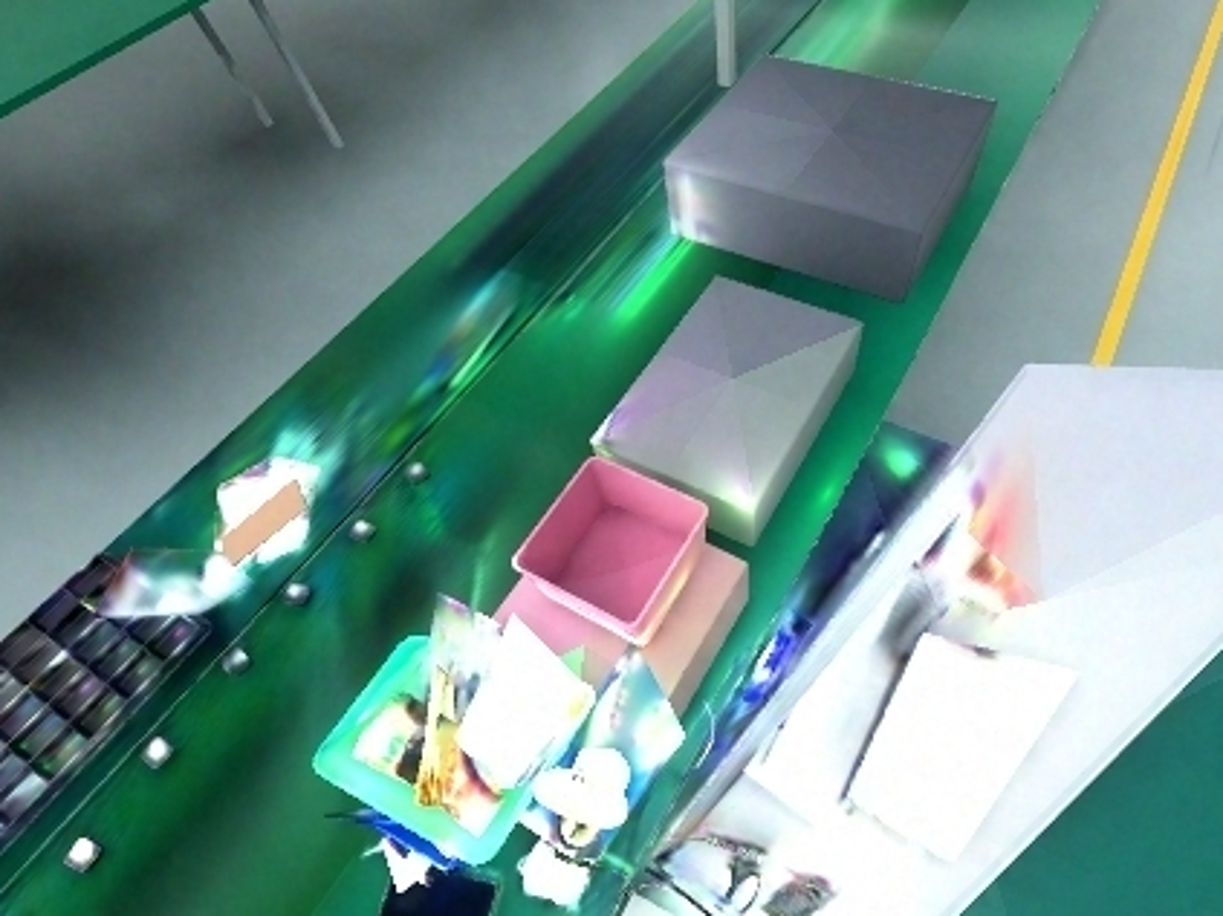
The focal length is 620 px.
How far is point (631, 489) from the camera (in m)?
0.955
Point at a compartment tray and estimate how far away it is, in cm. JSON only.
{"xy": [67, 709], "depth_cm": 107.9}
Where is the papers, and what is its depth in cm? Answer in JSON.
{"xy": [516, 726], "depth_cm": 83.7}
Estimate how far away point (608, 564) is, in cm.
97.4
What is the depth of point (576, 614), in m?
0.942
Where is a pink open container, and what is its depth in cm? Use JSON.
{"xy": [649, 553], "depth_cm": 98.0}
